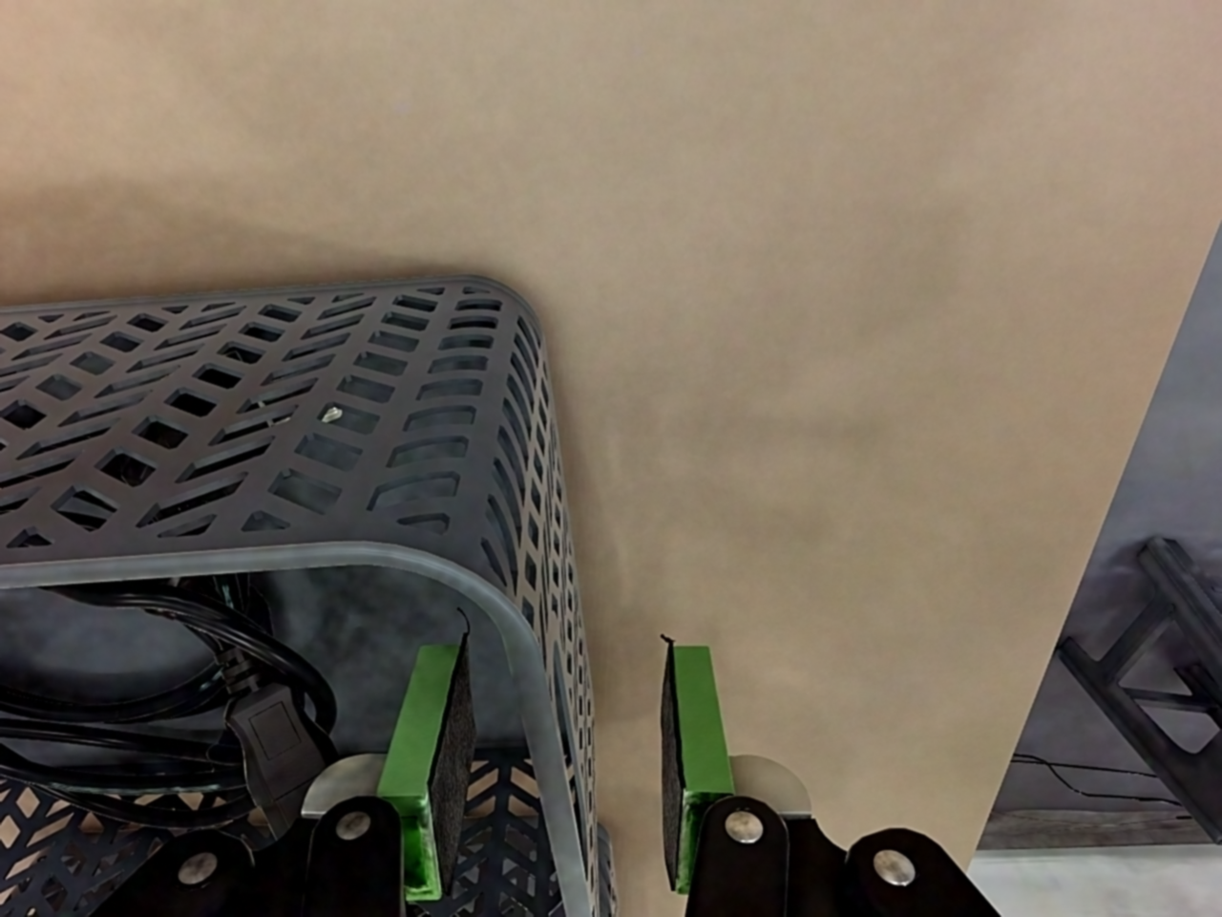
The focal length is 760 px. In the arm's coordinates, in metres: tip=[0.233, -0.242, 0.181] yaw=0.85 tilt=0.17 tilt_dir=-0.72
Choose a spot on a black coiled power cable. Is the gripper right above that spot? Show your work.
Black coiled power cable: pixel (215, 695)
Where the gripper would land: (582, 408)
Error right in the picture: about -0.142 m
Error up in the picture: about -0.116 m
Picture right, in the arm's axes = (cos(yaw), sin(yaw)) = (cos(0.85), sin(0.85)) = (0.660, 0.751)
Picture up, in the arm's axes = (-sin(yaw), cos(yaw)) = (-0.751, 0.660)
Move = error right * picture right + error up * picture up = -0.142 * (0.660, 0.751) + (-0.116) * (-0.751, 0.660) = (-0.007, -0.183) m
New position = tip + move = (0.233, -0.242) + (-0.007, -0.183) = (0.226, -0.425) m
Length of the move = sqrt((-0.007)^2 + (-0.183)^2) = 0.183 m
Lined up (within 0.02 m)? 0.183 >= 0.02, so no
